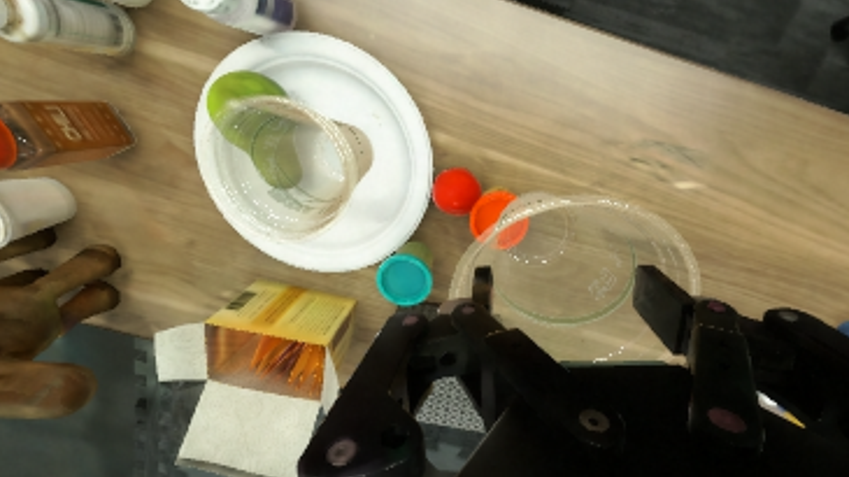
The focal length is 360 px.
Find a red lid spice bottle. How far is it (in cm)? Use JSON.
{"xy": [73, 138], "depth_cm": 29.6}
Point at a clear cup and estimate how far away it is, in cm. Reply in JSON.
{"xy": [264, 180], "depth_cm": 27.2}
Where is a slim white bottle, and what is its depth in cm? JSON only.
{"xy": [31, 12], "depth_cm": 24.7}
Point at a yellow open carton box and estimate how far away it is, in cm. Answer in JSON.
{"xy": [254, 424], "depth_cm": 33.7}
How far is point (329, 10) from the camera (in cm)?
30.8
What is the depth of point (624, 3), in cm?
121.7
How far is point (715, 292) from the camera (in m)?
0.386
